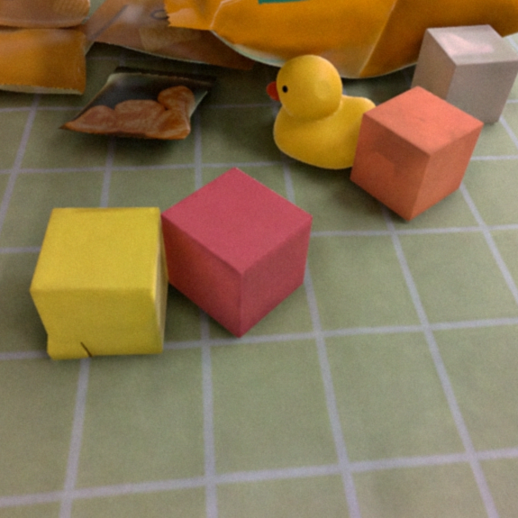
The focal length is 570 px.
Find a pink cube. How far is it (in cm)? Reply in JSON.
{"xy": [222, 253], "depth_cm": 17.3}
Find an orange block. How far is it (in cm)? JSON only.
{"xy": [430, 160], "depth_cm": 21.5}
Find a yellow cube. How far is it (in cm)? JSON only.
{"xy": [90, 264], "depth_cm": 16.8}
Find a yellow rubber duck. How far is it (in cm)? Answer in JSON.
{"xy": [318, 104], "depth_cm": 23.9}
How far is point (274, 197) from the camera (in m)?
0.191
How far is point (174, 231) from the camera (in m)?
0.183
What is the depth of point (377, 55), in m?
0.298
